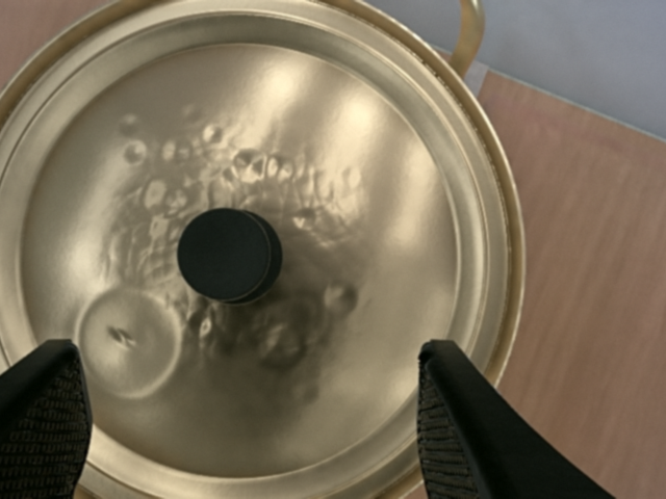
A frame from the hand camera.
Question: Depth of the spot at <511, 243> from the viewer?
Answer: The distance from the camera to the spot at <511, 243> comes out to 18.9 centimetres.

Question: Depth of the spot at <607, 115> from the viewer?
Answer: The distance from the camera to the spot at <607, 115> comes out to 26.3 centimetres.

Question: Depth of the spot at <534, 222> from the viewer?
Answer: The distance from the camera to the spot at <534, 222> comes out to 25.9 centimetres.

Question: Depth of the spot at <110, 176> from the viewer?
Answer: The distance from the camera to the spot at <110, 176> comes out to 18.3 centimetres.

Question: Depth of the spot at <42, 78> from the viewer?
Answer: The distance from the camera to the spot at <42, 78> comes out to 18.5 centimetres.

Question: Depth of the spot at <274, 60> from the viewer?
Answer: The distance from the camera to the spot at <274, 60> comes out to 19.1 centimetres.

